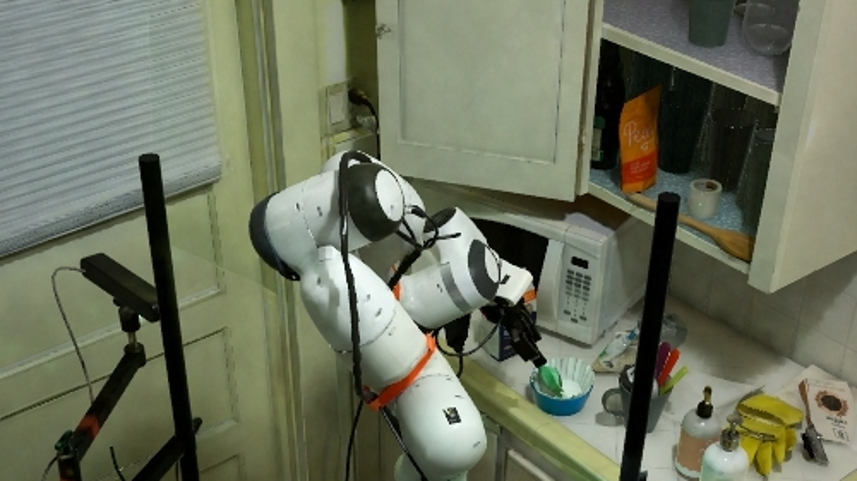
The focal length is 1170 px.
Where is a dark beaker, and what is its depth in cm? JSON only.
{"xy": [688, 125], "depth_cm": 217.1}
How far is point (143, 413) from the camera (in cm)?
261.7
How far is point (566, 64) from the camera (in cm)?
205.8
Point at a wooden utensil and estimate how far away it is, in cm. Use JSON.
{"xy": [731, 240], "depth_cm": 200.9}
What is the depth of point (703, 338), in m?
2.420
